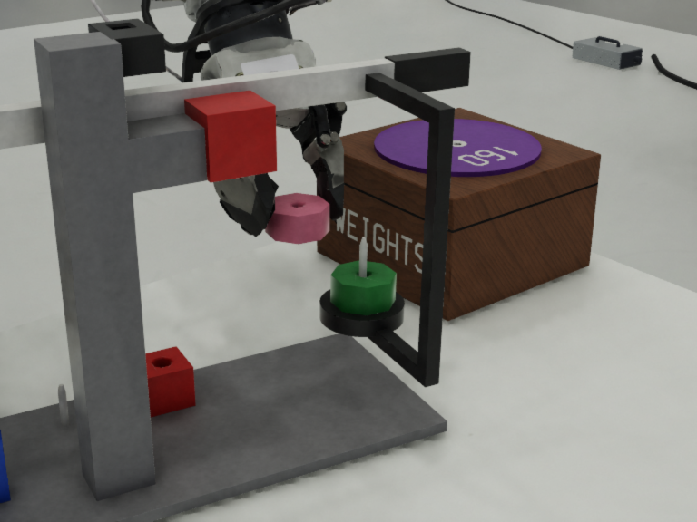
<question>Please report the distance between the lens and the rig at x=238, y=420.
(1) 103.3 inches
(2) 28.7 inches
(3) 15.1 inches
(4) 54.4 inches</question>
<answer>2</answer>
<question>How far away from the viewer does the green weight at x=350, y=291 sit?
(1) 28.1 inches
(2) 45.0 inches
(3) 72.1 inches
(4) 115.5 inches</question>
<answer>1</answer>
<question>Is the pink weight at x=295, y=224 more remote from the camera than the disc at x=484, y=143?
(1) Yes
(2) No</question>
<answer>2</answer>
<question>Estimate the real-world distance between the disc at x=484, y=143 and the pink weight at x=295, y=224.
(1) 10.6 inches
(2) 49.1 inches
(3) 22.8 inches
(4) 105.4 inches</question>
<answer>1</answer>
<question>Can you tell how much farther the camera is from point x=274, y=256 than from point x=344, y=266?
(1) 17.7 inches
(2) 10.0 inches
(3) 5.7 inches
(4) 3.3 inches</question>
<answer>2</answer>
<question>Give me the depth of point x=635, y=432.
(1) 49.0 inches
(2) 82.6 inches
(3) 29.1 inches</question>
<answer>3</answer>
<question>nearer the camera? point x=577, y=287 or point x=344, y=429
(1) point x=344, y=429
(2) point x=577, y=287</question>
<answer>1</answer>
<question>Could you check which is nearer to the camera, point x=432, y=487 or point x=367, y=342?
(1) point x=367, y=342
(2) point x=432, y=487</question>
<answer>2</answer>
